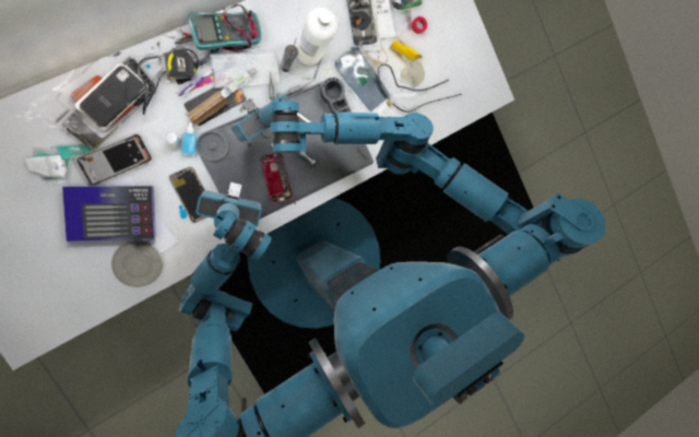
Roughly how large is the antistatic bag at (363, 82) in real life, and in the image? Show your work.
Actual size ≈ 20.5 cm
Opposite edges: (344, 53), (383, 111)
Apparent size = √((383 − 344)² + (111 − 53)²) = 70 px
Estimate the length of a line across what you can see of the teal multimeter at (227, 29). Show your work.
Actual size ≈ 19.3 cm
Opposite edges: (188, 36), (260, 24)
Apparent size = √((260 − 188)² + (36 − 24)²) = 73 px
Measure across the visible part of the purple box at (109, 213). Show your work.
Actual size ≈ 14.0 cm
Opposite edges: (108, 185), (110, 240)
Apparent size = √((110 − 108)² + (240 − 185)²) = 55 px
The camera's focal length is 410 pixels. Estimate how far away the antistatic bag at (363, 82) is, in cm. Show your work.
Distance from the camera = focal length × actual size / apparent size = 410 × 20.5 / 70 = 120.1 cm
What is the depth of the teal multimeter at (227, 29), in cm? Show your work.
Distance from the camera = focal length × actual size / apparent size = 410 × 19.3 / 73 = 108.4 cm
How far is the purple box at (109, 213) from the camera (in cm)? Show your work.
Distance from the camera = focal length × actual size / apparent size = 410 × 14.0 / 55 = 104.4 cm
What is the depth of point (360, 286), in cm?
87.1
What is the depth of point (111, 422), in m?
1.794
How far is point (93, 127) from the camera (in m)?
1.063
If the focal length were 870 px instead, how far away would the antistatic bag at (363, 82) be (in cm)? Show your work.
Distance from the camera = focal length × actual size / apparent size = 870 × 20.5 / 70 = 254.8 cm
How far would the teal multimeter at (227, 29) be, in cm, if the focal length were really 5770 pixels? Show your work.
Distance from the camera = focal length × actual size / apparent size = 5770 × 19.3 / 73 = 1525.5 cm
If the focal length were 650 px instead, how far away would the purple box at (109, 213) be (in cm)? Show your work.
Distance from the camera = focal length × actual size / apparent size = 650 × 14.0 / 55 = 165.5 cm
